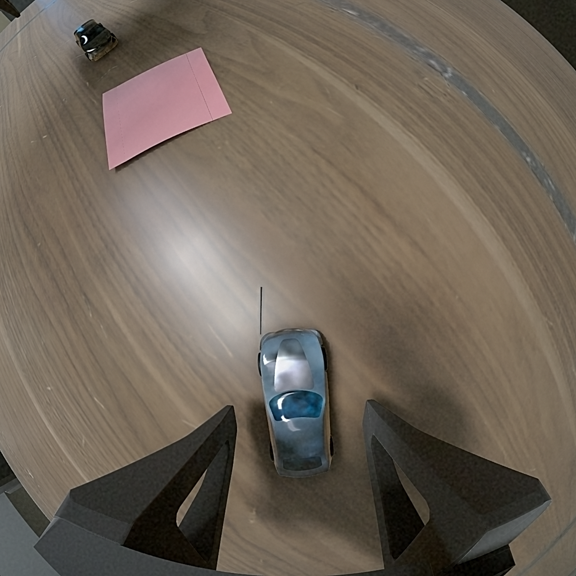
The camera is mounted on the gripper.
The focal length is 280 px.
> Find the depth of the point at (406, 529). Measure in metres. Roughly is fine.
Approximately 0.06 m.
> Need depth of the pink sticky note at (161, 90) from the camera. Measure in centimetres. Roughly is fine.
The pink sticky note at (161, 90) sits about 13 cm away.
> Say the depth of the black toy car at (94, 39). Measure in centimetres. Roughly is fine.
About 13 cm.
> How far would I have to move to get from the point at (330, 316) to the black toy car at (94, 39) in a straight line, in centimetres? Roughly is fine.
Best guess: 29 cm.
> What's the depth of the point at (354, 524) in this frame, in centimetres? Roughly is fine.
Looks like 12 cm.
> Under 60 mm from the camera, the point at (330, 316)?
nope
